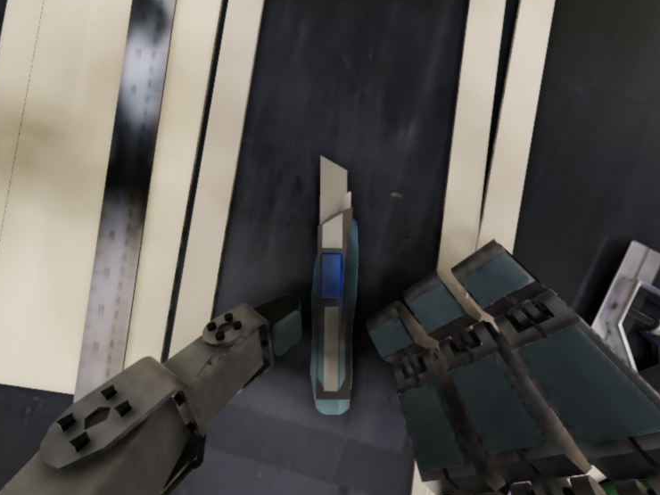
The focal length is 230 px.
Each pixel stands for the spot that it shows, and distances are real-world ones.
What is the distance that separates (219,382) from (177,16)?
0.775 ft

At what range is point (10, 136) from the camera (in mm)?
160

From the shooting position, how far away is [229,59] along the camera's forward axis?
0.16 meters

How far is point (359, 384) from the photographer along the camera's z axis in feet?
0.53

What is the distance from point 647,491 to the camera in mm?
65

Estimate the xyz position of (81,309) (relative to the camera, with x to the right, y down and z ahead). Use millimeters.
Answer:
(-170, 43, 158)

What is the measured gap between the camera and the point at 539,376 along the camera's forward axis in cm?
8.4

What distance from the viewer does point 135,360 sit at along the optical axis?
0.16 metres

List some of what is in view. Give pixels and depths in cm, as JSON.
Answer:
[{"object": "teal utility knife", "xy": [330, 371], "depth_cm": 14.6}, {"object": "long cream strip", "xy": [522, 60], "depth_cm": 15.8}, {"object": "cream board", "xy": [81, 47], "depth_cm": 16.0}, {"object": "long steel ruler", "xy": [122, 253], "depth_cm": 15.7}]

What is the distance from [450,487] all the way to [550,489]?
0.04m

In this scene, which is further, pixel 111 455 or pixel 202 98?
pixel 202 98

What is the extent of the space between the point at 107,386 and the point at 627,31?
1.212 ft

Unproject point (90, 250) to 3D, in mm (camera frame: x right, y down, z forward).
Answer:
(-165, 2, 159)

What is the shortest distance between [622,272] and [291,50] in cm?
27.7

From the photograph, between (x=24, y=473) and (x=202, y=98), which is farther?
(x=202, y=98)

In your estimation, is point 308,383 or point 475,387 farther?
point 308,383

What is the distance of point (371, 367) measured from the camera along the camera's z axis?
161mm

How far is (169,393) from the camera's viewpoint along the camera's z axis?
76 millimetres
